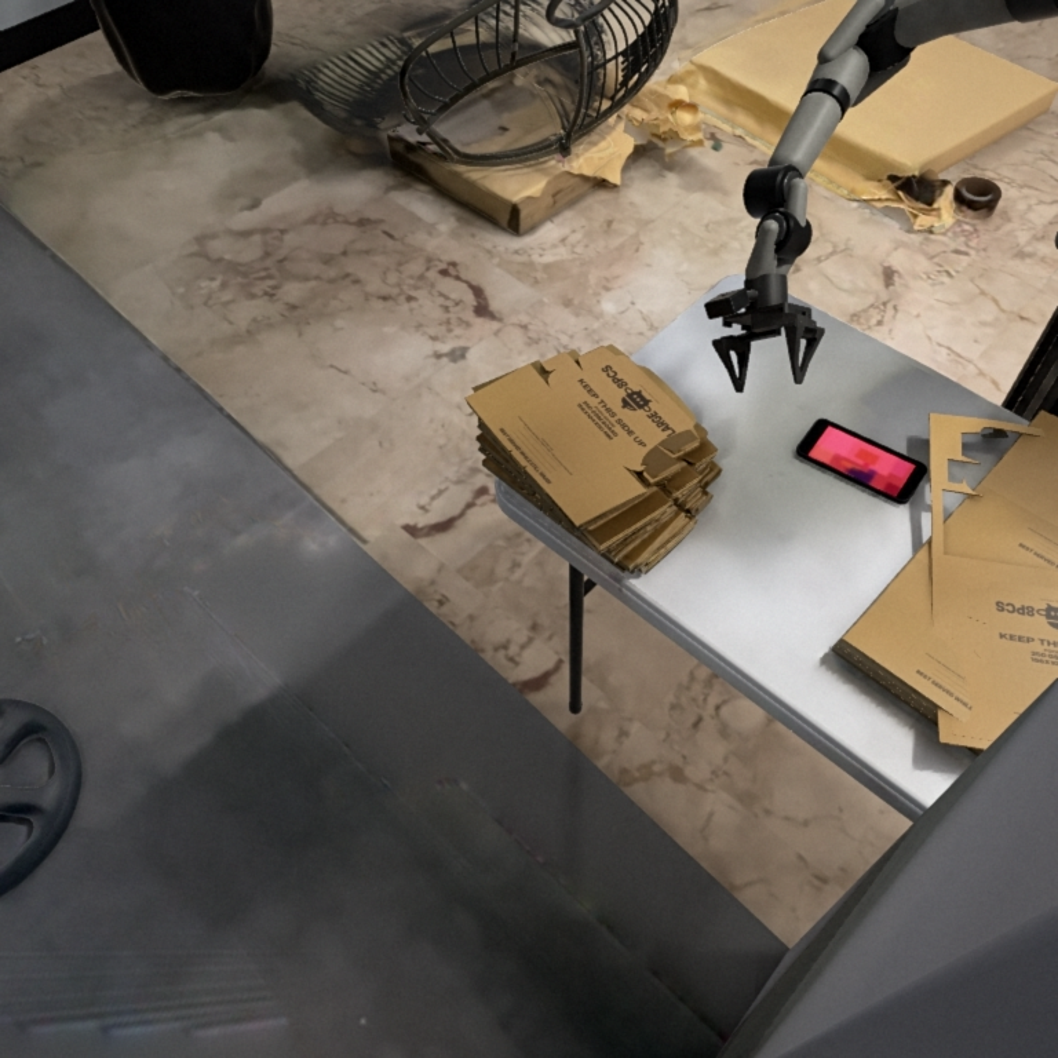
Query: If you measured from the camera, would the black phone near (903, 481) or the black wire basket near (656, 25) be closer? Use a full sentence.
Result: Measured from the camera, the closer of the black phone near (903, 481) and the black wire basket near (656, 25) is the black phone.
